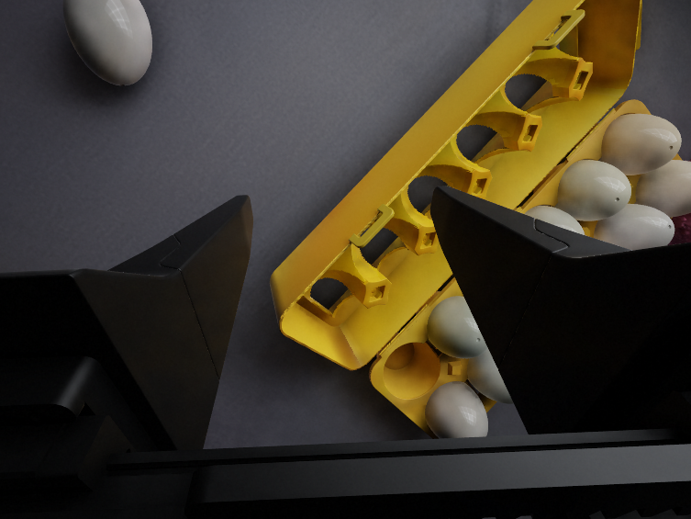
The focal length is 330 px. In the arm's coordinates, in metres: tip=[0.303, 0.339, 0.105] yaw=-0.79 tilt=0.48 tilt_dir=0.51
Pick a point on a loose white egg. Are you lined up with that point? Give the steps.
Loose white egg: pixel (127, 50)
Going straight down, the gripper lands at: (304, 199)
Error right in the image ≈ -0.094 m
Error up in the image ≈ 0.083 m
Image right, in the arm's axes = (cos(yaw), sin(yaw)) = (cos(-0.79), sin(-0.79)) = (0.704, -0.710)
Image up, in the arm's axes = (-sin(yaw), cos(yaw)) = (0.710, 0.704)
Move = error right × image right + error up × image up = -0.094 × (0.704, -0.710) + 0.083 × (0.710, 0.704) = (-0.007, 0.125) m
Target = tip + move = (0.303, 0.339) + (-0.007, 0.125) = (0.296, 0.464) m
Distance to move = √((-0.007)² + 0.125²) = 0.125 m
Lined up (within 0.02 m)? 0.125 ≥ 0.02, so no
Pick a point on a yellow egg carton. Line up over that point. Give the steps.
Yellow egg carton: pixel (384, 289)
Going straight down, the gripper lands at: (304, 199)
Error right in the image ≈ 0.039 m
Error up in the image ≈ -0.054 m
Image right, in the arm's axes = (cos(yaw), sin(yaw)) = (cos(-0.79), sin(-0.79)) = (0.704, -0.710)
Image up, in the arm's axes = (-sin(yaw), cos(yaw)) = (0.710, 0.704)
Move = error right × image right + error up × image up = 0.039 × (0.704, -0.710) + (-0.054) × (0.710, 0.704) = (-0.011, -0.066) m
Target = tip + move = (0.303, 0.339) + (-0.011, -0.066) = (0.292, 0.273) m
Distance to move = √((-0.011)² + (-0.066)²) = 0.067 m
Lined up to begin with (within 0.02 m)? 0.067 ≥ 0.02, so no
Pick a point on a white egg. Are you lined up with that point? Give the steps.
White egg: pixel (449, 419)
Going straight down, the gripper lands at: (304, 199)
Error right in the image ≈ 0.082 m
Error up in the image ≈ -0.145 m
Image right, in the arm's axes = (cos(yaw), sin(yaw)) = (cos(-0.79), sin(-0.79)) = (0.704, -0.710)
Image up, in the arm's axes = (-sin(yaw), cos(yaw)) = (0.710, 0.704)
Move = error right × image right + error up × image up = 0.082 × (0.704, -0.710) + (-0.145) × (0.710, 0.704) = (-0.045, -0.160) m
Target = tip + move = (0.303, 0.339) + (-0.045, -0.160) = (0.258, 0.179) m
Distance to move = √((-0.045)² + (-0.160)²) = 0.166 m
Lined up (within 0.02 m)? 0.166 ≥ 0.02, so no
